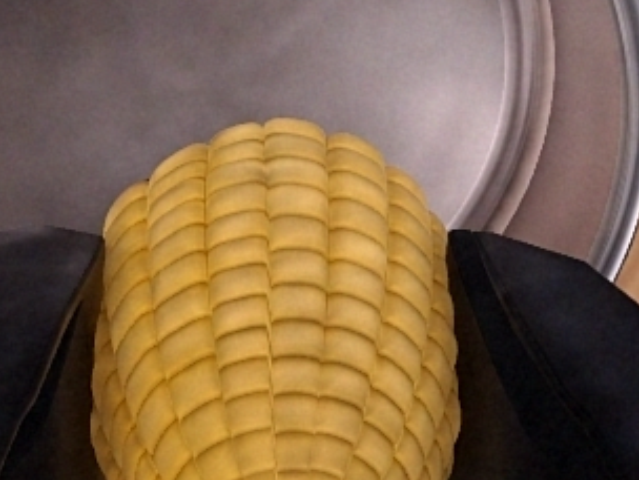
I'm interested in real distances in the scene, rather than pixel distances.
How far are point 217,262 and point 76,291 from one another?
1.1cm

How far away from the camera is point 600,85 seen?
5.17 inches

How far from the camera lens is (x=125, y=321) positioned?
8.4 centimetres

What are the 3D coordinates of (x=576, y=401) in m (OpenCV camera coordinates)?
(0.015, 0.010, 0.069)

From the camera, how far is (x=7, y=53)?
0.144m

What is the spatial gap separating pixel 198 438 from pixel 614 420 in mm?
26

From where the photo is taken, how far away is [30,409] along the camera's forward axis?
67 millimetres

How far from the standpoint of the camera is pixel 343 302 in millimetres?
79

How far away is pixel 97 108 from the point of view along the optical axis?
0.485ft

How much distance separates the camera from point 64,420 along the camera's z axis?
0.074 meters

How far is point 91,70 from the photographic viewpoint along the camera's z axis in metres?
0.145

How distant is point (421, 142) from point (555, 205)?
2.1 cm

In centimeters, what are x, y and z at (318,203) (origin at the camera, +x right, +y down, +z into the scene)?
(0.0, -0.3, 8.7)

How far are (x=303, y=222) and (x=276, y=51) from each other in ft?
0.220

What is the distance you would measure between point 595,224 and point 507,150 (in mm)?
25

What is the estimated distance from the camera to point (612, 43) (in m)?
0.124

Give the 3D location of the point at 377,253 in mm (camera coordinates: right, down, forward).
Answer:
(4, 1, 85)
